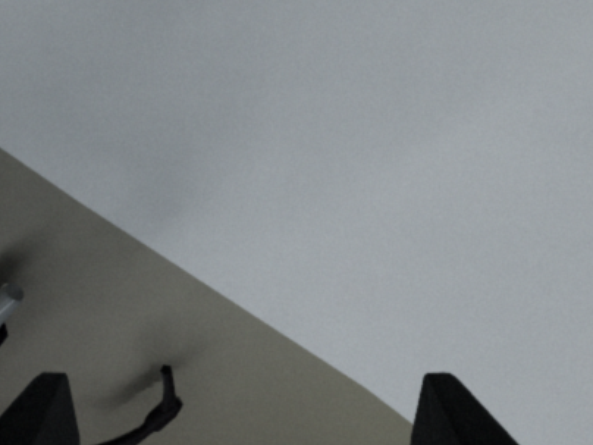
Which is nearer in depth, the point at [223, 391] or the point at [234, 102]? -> The point at [234, 102] sits closer.
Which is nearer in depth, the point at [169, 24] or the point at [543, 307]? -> The point at [169, 24] sits closer.
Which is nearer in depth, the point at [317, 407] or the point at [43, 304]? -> The point at [43, 304] sits closer.
